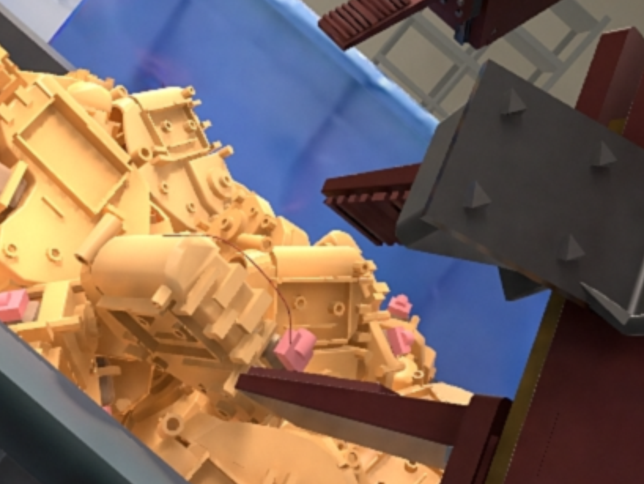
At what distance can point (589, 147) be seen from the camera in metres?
0.151

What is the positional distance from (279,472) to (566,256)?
0.596 feet

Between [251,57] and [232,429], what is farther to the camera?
[251,57]

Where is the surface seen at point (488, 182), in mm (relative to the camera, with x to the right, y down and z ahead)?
(24, -9, 144)

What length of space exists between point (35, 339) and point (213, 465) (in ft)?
0.223

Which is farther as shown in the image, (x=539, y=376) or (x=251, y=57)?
(x=251, y=57)

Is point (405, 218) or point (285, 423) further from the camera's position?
point (285, 423)

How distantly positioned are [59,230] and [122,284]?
0.060 metres

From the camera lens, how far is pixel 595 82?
0.609 feet

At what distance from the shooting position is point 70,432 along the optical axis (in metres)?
0.249

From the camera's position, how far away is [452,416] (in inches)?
6.94

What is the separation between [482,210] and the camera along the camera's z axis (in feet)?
0.466

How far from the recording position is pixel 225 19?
0.653m

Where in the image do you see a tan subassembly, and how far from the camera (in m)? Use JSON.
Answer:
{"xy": [144, 294], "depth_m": 0.295}

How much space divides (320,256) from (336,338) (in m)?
0.036

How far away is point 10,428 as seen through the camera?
0.250 m

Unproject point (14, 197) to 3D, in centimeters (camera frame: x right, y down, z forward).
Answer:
(-10.7, -1.5, 34.1)

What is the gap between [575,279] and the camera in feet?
0.475
